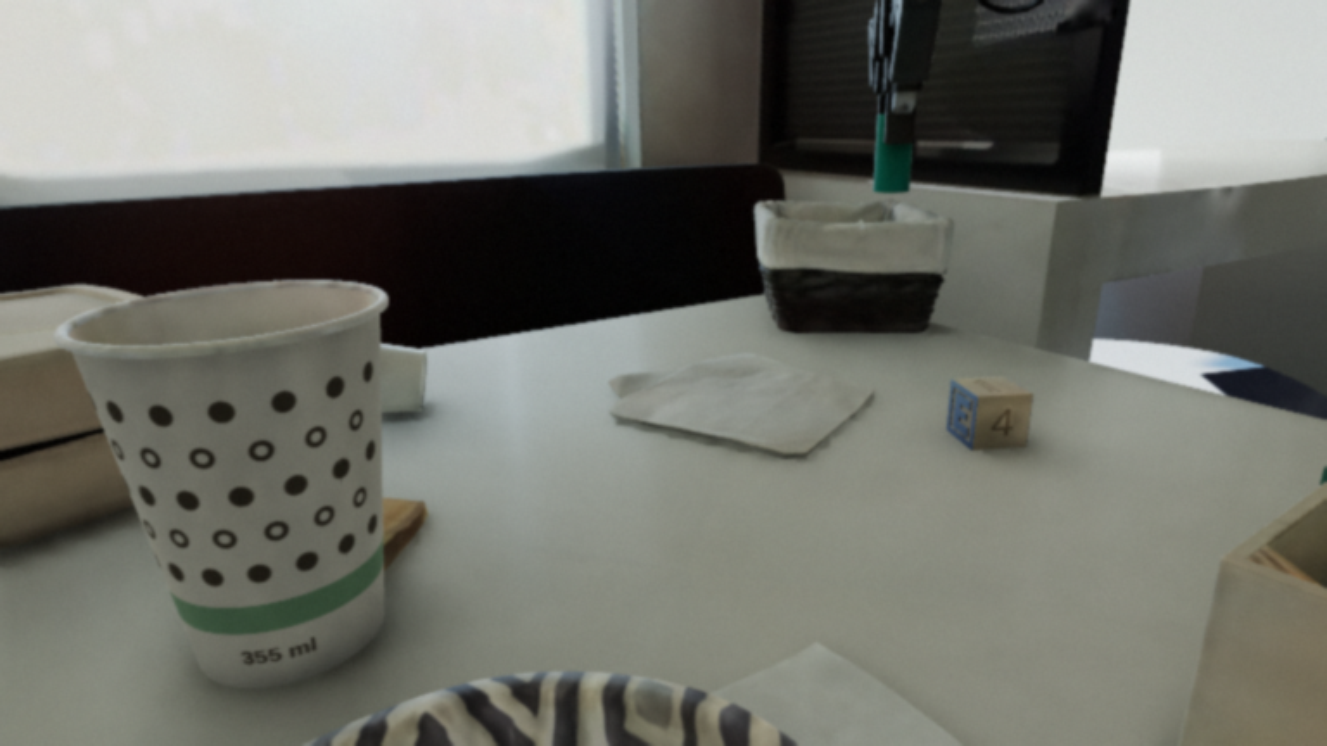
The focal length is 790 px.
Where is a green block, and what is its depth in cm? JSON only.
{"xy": [897, 177], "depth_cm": 62.7}
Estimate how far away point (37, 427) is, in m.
0.318
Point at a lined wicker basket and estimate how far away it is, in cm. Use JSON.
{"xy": [837, 265], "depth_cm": 60.1}
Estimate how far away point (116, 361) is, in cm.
20.1
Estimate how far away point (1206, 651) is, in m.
0.196
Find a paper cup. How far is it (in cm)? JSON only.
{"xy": [291, 422], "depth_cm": 21.8}
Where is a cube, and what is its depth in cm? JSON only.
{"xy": [996, 418], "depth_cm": 40.1}
